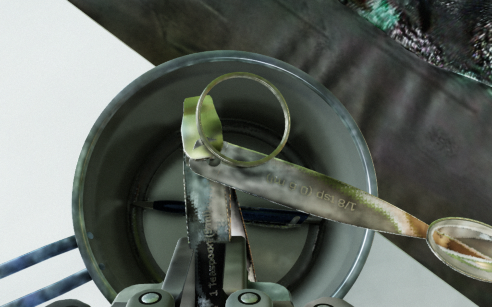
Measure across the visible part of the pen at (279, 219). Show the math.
Actual size ≈ 1.4 cm
Opposite edges: (279, 228), (281, 209)
Size in pixels = √((281 - 279)² + (228 - 209)²) = 19 px
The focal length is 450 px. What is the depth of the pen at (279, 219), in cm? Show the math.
Distance = focal length × actual size / size in pixels = 450 × 1.4 / 19 = 33.2 cm
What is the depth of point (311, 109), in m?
0.294
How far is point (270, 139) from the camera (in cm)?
36.8
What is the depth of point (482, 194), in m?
0.587
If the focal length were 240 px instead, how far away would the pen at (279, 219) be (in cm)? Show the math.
Distance = focal length × actual size / size in pixels = 240 × 1.4 / 19 = 17.7 cm
